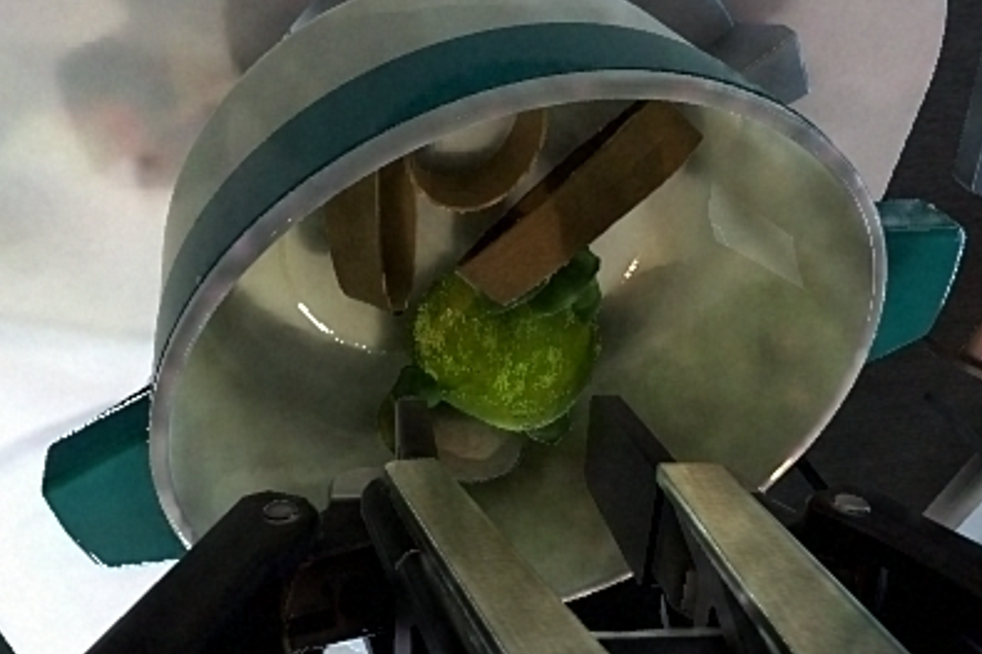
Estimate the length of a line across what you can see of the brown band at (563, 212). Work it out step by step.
Physical size ≈ 5.3 cm
Edges: (473, 288), (683, 113)
Size in the image = sqrt((683 - 473)^2 + (288 - 113)^2) = 273 px
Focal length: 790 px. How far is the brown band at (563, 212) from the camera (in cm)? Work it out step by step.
Distance = focal length * physical size / size in the image = 790 * 5.3 / 273 = 15.3 cm
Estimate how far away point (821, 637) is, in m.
0.076
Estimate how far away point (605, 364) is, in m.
0.202
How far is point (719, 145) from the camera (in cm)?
16.1
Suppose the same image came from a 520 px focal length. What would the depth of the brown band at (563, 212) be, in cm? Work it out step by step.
Distance = focal length * physical size / size in the image = 520 * 5.3 / 273 = 10.1 cm
